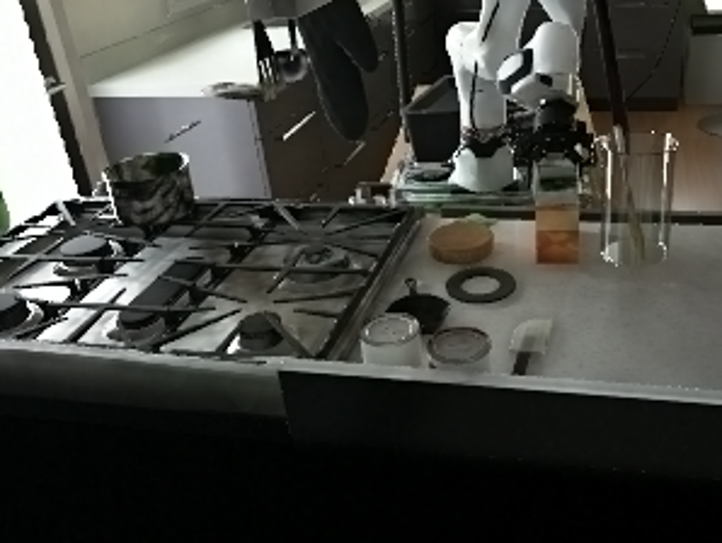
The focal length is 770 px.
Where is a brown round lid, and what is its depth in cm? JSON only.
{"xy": [449, 250], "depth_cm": 131.2}
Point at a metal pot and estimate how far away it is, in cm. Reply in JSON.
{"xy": [132, 192], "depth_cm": 141.5}
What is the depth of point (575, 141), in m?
1.406
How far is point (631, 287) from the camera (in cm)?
121.5
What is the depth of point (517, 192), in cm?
191.4
